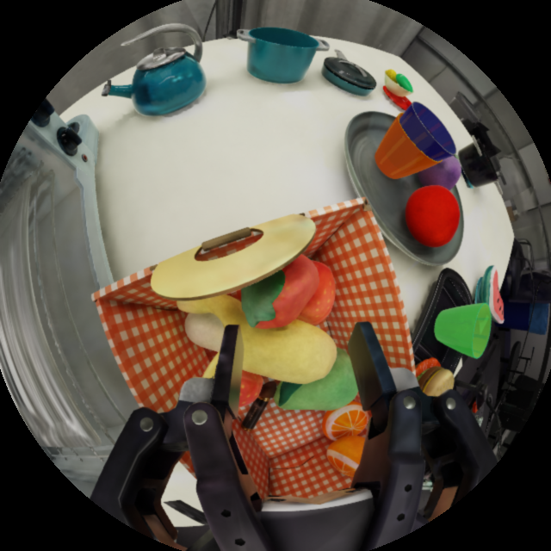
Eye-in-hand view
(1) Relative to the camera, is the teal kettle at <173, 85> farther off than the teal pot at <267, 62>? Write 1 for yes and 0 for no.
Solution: 0
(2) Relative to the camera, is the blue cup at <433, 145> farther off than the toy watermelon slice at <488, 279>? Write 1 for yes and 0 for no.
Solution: 0
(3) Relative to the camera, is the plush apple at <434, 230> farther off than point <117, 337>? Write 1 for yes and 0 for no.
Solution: 1
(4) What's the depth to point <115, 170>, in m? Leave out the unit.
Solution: 0.176
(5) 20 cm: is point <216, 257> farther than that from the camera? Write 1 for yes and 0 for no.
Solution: 0
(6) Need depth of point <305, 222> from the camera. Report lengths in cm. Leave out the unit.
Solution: 9.2
